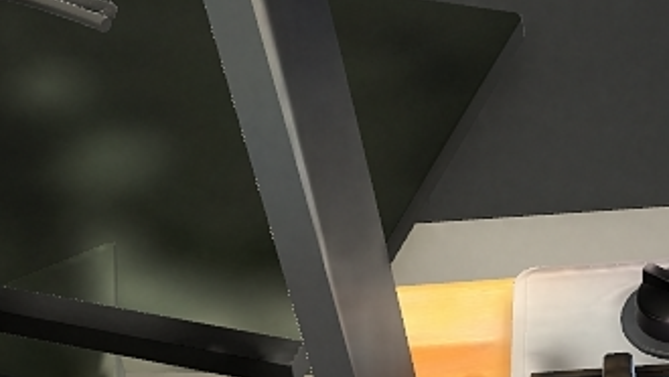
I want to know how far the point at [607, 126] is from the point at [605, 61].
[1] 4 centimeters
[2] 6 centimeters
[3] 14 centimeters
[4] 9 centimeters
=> 4
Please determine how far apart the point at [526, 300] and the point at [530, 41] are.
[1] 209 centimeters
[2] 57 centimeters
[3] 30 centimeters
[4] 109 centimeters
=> 4
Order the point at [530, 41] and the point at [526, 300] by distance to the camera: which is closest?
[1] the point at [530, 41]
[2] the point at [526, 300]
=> 2
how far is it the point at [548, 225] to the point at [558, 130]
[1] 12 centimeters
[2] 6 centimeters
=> 1
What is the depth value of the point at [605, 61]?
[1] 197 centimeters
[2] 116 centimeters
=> 1
